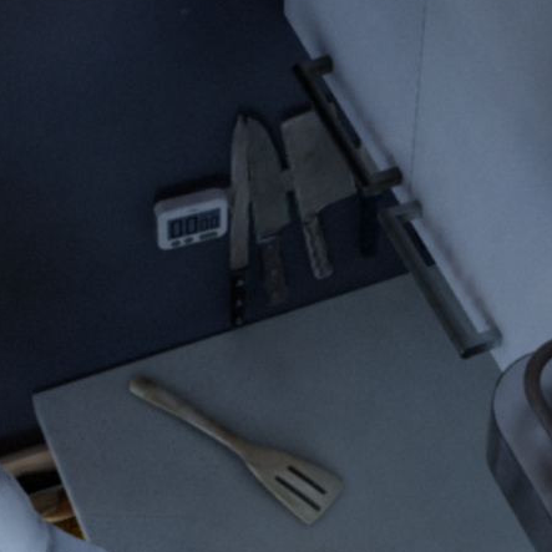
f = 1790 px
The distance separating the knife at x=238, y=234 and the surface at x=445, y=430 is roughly 34 centimeters.
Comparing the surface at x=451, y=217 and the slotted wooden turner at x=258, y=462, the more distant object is the slotted wooden turner at x=258, y=462.
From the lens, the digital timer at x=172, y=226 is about 195 centimeters away.
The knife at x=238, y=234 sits 204 centimeters from the camera.
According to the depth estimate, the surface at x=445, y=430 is 210 centimeters from the camera.
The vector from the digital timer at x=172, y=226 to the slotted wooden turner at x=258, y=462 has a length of 30 centimeters.
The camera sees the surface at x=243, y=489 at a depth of 205 centimeters.
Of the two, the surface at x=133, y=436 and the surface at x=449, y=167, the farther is the surface at x=133, y=436.
